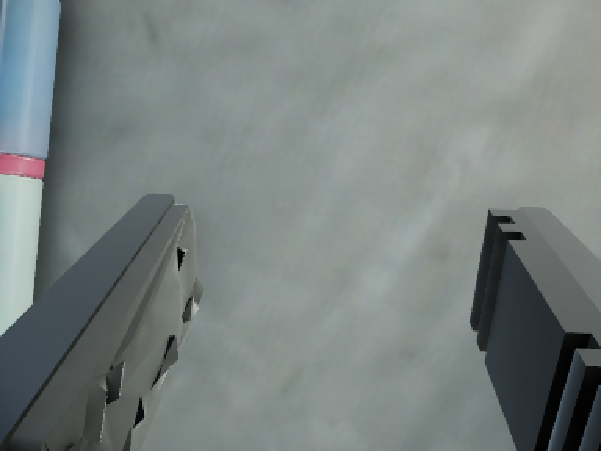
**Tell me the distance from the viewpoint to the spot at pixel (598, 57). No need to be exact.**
0.15 m.

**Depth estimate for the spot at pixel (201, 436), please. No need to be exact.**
0.15 m.

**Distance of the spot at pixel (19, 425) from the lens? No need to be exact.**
0.03 m.

